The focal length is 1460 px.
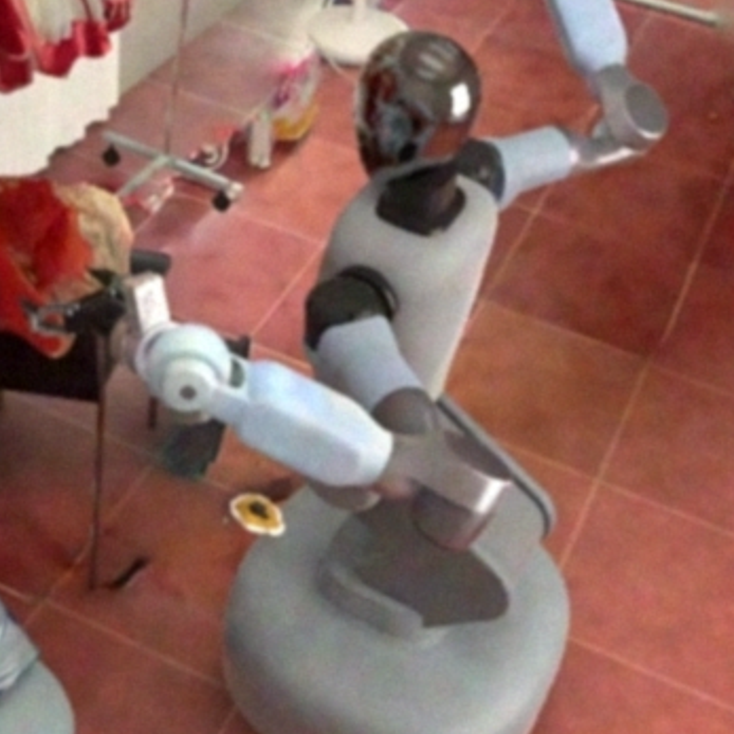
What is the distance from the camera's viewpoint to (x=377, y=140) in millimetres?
1974

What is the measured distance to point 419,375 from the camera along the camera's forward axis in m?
2.18

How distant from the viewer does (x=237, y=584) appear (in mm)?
2573

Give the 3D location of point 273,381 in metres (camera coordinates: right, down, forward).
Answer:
(-0.105, 0.016, 1.657)

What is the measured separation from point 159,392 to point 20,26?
0.95m

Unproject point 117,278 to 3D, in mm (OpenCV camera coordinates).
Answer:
(-311, -110, 1805)

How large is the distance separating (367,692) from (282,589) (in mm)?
236

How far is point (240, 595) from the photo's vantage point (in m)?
2.55

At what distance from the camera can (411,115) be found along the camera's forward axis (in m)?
1.92

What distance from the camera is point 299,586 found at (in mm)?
2552

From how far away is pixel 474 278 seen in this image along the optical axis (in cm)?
212.3

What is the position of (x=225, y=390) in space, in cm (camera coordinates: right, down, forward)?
(-15.7, 2.5, 162.0)

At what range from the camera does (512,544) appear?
2371 mm

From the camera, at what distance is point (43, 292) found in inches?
90.38
